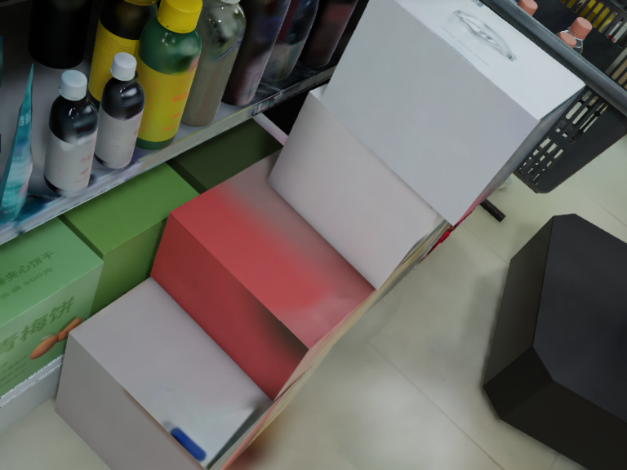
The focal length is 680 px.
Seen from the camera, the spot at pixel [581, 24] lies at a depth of 1069 mm.
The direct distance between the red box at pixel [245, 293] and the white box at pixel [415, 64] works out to 424 mm.
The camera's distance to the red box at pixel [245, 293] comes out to 1048 mm.
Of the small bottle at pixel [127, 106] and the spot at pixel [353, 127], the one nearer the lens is the small bottle at pixel [127, 106].
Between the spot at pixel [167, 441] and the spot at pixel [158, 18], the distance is 632 mm.
